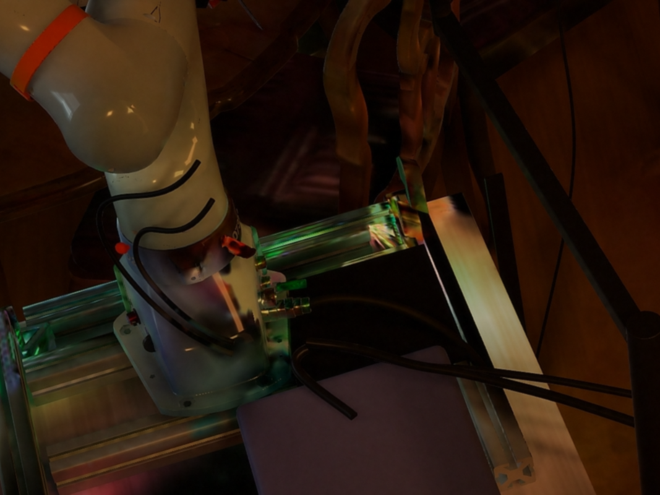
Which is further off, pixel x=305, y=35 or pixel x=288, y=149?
Pixel x=305, y=35

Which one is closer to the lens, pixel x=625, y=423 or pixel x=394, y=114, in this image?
Pixel x=625, y=423

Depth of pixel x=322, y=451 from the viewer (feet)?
7.3 ft

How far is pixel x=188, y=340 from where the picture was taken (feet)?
7.5 ft

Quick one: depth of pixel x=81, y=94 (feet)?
6.9 ft

